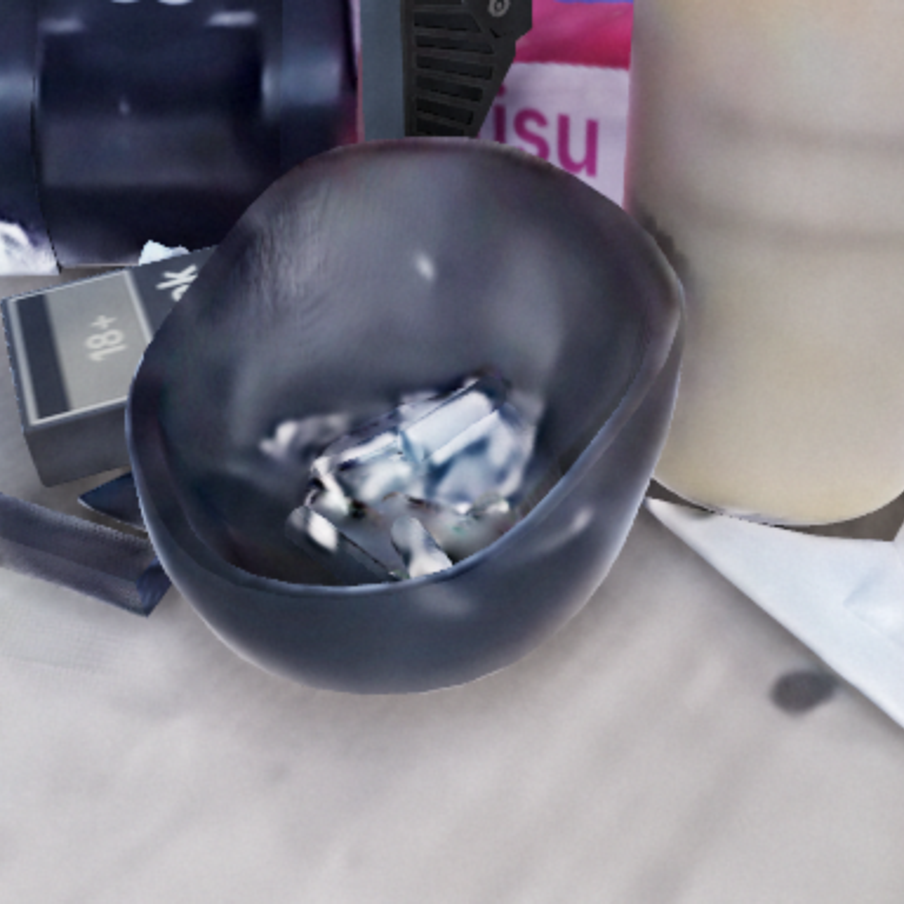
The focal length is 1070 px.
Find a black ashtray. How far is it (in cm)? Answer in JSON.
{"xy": [389, 227], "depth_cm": 21.2}
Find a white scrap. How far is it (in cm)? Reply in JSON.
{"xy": [862, 599], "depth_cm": 19.1}
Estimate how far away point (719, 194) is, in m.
0.171
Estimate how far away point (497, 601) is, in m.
0.170
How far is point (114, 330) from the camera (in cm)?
25.3
